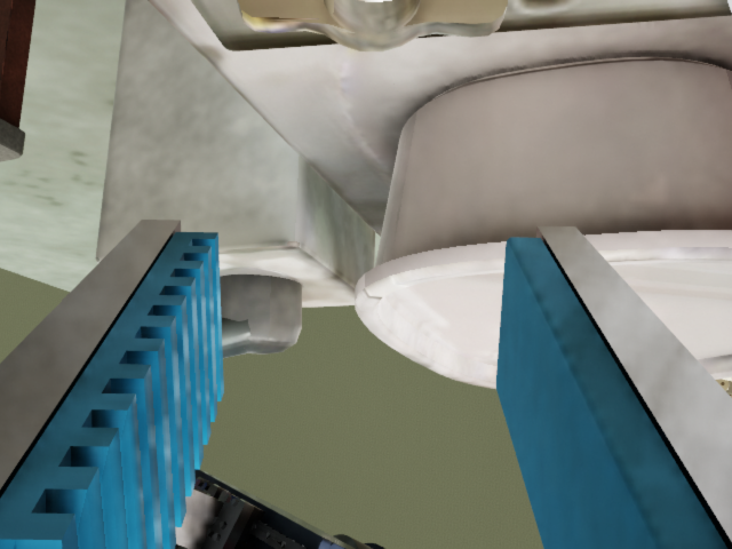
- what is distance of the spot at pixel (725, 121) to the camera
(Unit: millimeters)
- About 231 millimeters.
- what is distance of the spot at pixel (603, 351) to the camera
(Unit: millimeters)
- About 61 millimeters.
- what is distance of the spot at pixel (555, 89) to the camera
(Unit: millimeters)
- About 240 millimeters.
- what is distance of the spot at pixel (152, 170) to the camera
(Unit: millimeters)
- About 335 millimeters.
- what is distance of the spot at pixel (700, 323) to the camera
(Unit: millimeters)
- About 322 millimeters.
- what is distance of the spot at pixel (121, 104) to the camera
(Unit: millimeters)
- About 349 millimeters.
